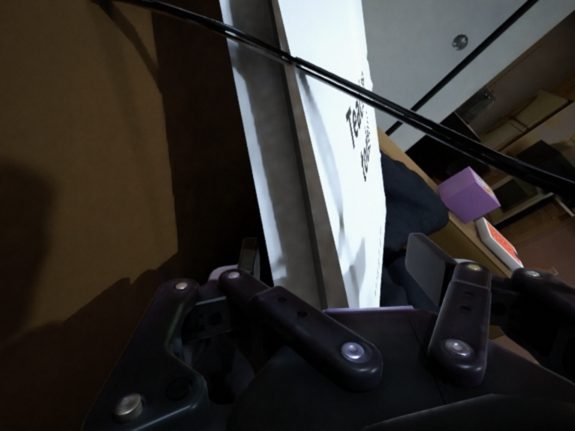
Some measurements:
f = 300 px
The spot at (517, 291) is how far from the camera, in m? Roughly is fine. roughly 0.11 meters
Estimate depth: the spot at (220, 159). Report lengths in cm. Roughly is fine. roughly 17 centimeters
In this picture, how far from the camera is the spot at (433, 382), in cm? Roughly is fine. roughly 7 centimeters
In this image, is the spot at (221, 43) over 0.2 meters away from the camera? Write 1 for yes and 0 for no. 0
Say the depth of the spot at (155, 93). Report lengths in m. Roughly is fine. roughly 0.11 meters
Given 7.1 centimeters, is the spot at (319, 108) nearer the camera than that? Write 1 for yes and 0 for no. 0
